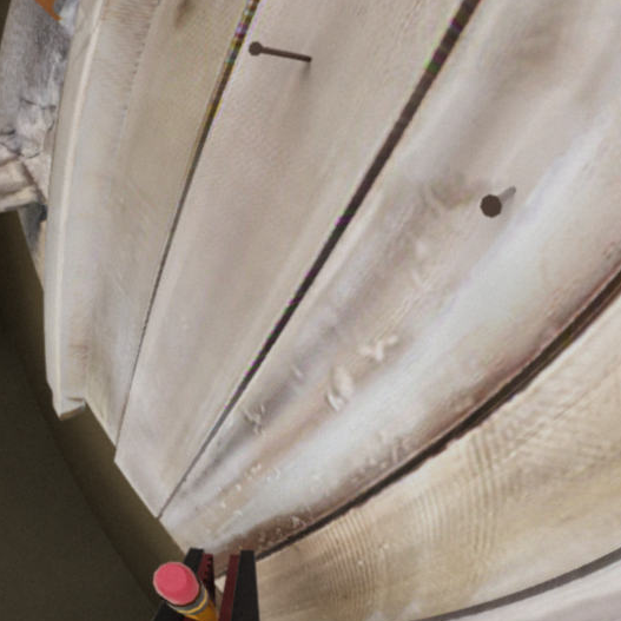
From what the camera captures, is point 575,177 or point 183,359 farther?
point 183,359

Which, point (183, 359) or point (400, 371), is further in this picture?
point (183, 359)

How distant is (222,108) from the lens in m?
0.144

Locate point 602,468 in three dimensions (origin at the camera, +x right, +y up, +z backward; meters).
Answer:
(0.083, -0.045, -0.094)

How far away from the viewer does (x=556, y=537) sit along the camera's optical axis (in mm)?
107

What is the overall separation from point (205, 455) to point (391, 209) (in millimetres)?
175

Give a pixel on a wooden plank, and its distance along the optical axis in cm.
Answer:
[524,224], 9.5 cm

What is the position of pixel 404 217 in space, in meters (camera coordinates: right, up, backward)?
(0.027, 0.026, -0.116)

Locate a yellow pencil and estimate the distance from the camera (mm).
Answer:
(172, 579), 58 mm

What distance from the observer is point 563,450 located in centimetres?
10.1

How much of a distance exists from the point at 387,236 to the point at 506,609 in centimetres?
15.0

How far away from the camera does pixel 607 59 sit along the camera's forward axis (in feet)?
0.225

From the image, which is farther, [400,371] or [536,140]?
[400,371]

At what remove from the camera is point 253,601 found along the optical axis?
89 mm

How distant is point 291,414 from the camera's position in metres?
0.169

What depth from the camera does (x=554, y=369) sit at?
0.099m

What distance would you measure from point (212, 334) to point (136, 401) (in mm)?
119

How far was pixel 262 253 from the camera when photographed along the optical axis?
0.153m

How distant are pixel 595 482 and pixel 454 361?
5.8 cm
